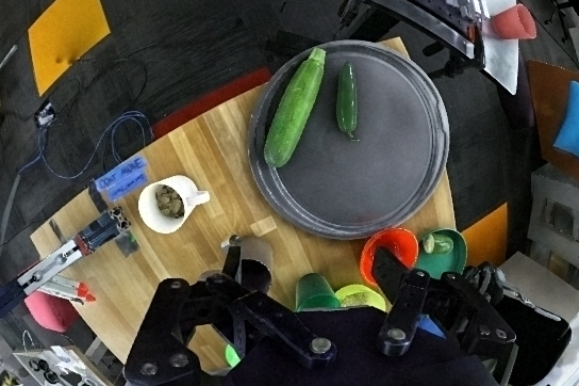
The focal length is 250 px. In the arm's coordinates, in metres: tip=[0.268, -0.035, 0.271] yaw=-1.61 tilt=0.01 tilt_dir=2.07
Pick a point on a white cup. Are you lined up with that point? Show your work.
White cup: pixel (184, 186)
Spot straight below the gripper: (284, 182)
Error right in the picture ≈ -0.147 m
Error up in the picture ≈ 0.002 m
Picture right, in the arm's axes = (cos(yaw), sin(yaw)) = (cos(-1.61), sin(-1.61)) = (-0.039, -0.999)
Picture up, in the arm's axes = (-sin(yaw), cos(yaw)) = (0.999, -0.039)
Move = error right × picture right + error up × picture up = -0.147 × (-0.039, -0.999) + 0.002 × (0.999, -0.039) = (0.008, 0.147) m
New position = tip + move = (0.268, -0.035) + (0.008, 0.147) = (0.276, 0.112) m
Distance to move = √(0.008² + 0.147²) = 0.147 m
Lined up (within 0.02 m)? 0.147 ≥ 0.02, so no
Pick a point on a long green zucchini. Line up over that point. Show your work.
Long green zucchini: pixel (291, 126)
Spot straight below the gripper: (284, 182)
Error right in the picture ≈ 0.004 m
Error up in the picture ≈ 0.087 m
Picture right, in the arm's axes = (cos(yaw), sin(yaw)) = (cos(-1.61), sin(-1.61)) = (-0.039, -0.999)
Picture up, in the arm's axes = (-sin(yaw), cos(yaw)) = (0.999, -0.039)
Move = error right × picture right + error up × picture up = 0.004 × (-0.039, -0.999) + 0.087 × (0.999, -0.039) = (0.087, -0.007) m
New position = tip + move = (0.268, -0.035) + (0.087, -0.007) = (0.355, -0.042) m
Distance to move = √(0.087² + (-0.007)²) = 0.087 m
Lined up before the move (within 0.02 m)? 0.087 ≥ 0.02, so no
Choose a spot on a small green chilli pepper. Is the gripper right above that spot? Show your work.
Small green chilli pepper: pixel (344, 121)
Spot straight below the gripper: (284, 182)
Error right in the picture ≈ 0.085 m
Error up in the picture ≈ 0.100 m
Picture right, in the arm's axes = (cos(yaw), sin(yaw)) = (cos(-1.61), sin(-1.61)) = (-0.039, -0.999)
Picture up, in the arm's axes = (-sin(yaw), cos(yaw)) = (0.999, -0.039)
Move = error right × picture right + error up × picture up = 0.085 × (-0.039, -0.999) + 0.100 × (0.999, -0.039) = (0.097, -0.089) m
New position = tip + move = (0.268, -0.035) + (0.097, -0.089) = (0.365, -0.124) m
Distance to move = √(0.097² + (-0.089)²) = 0.132 m
Lined up (within 0.02 m)? 0.132 ≥ 0.02, so no
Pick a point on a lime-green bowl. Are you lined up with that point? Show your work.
Lime-green bowl: pixel (375, 299)
Spot straight below the gripper: (284, 182)
Error right in the picture ≈ 0.190 m
Error up in the picture ≈ -0.222 m
Picture right, in the arm's axes = (cos(yaw), sin(yaw)) = (cos(-1.61), sin(-1.61)) = (-0.039, -0.999)
Picture up, in the arm's axes = (-sin(yaw), cos(yaw)) = (0.999, -0.039)
Move = error right × picture right + error up × picture up = 0.190 × (-0.039, -0.999) + (-0.222) × (0.999, -0.039) = (-0.229, -0.181) m
New position = tip + move = (0.268, -0.035) + (-0.229, -0.181) = (0.039, -0.216) m
Distance to move = √((-0.229)² + (-0.181)²) = 0.292 m
Lined up (within 0.02 m)? 0.292 ≥ 0.02, so no
